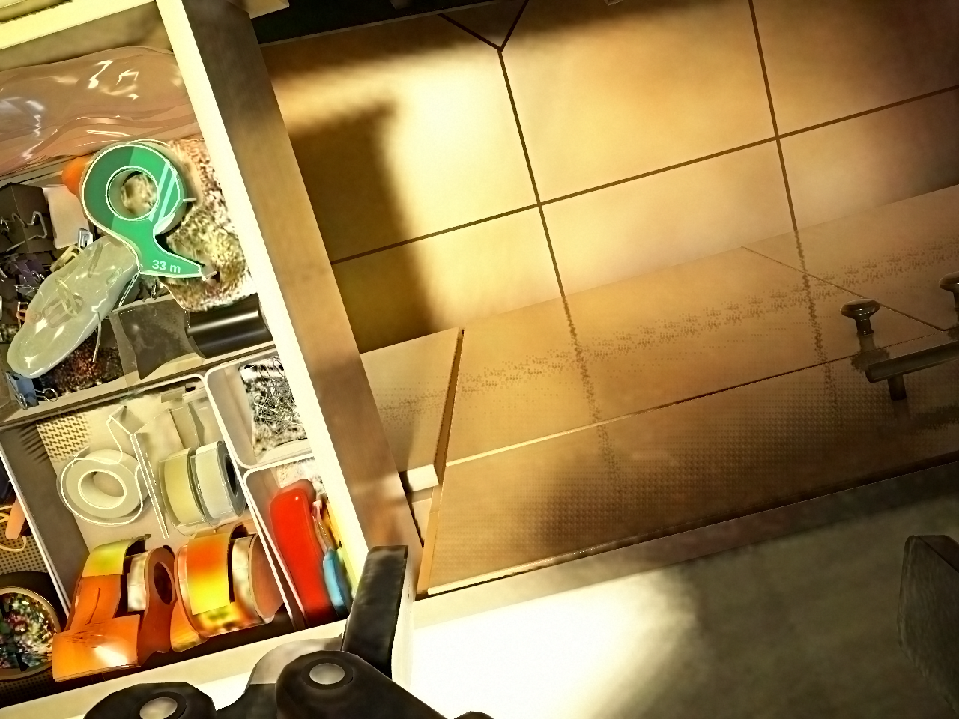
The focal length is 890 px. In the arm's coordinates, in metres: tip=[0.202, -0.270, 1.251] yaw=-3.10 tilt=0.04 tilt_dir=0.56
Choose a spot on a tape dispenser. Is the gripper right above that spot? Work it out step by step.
Tape dispenser: pixel (177, 183)
Where the gripper would land: (508, 198)
Offset right in the image ≈ -0.211 m
Offset up in the image ≈ 0.055 m
Image right, in the arm's axes = (cos(yaw), sin(yaw)) = (cos(-3.10), sin(-3.10)) = (-0.999, -0.042)
Image up, in the arm's axes = (-sin(yaw), cos(yaw)) = (0.042, -0.999)
Move = offset right * image right + offset up * image up = -0.211 * (-0.999, -0.042) + 0.055 * (0.042, -0.999) = (0.213, -0.046) m
Target = tip + move = (0.202, -0.270) + (0.213, -0.046) = (0.415, -0.316) m
Length of the move = sqrt(0.213^2 + (-0.046)^2) = 0.218 m
Lined up (within 0.02 m)? 0.218 >= 0.02, so no
